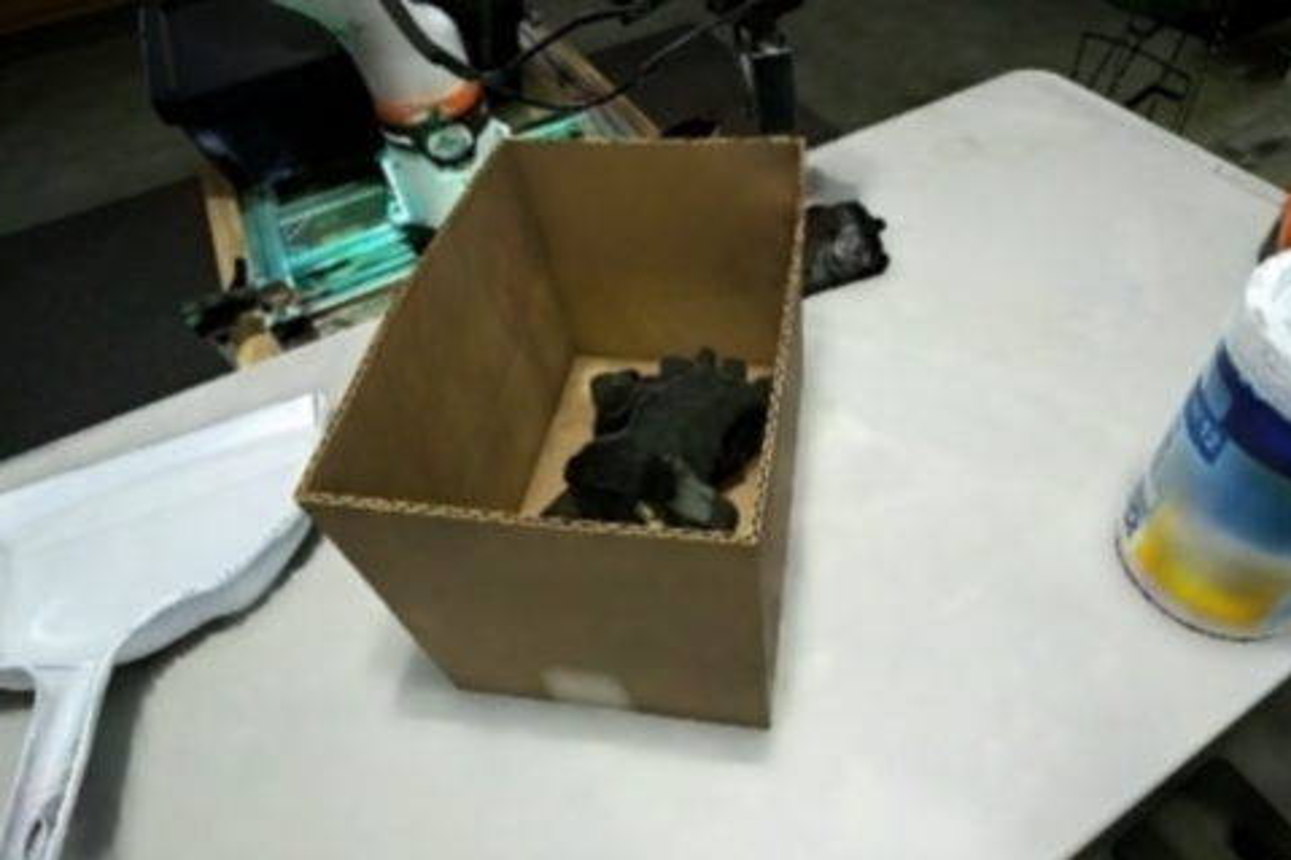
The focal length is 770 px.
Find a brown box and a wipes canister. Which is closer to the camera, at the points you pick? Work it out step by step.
Brown box: at (551, 238), depth ≈ 55.1 cm
Wipes canister: at (1211, 505), depth ≈ 39.8 cm
Compare the depths: 39.8 < 55.1
Answer: wipes canister
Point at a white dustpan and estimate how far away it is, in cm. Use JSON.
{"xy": [22, 572], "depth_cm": 53.5}
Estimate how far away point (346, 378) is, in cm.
64.9
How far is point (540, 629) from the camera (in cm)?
37.2
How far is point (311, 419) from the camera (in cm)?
60.4
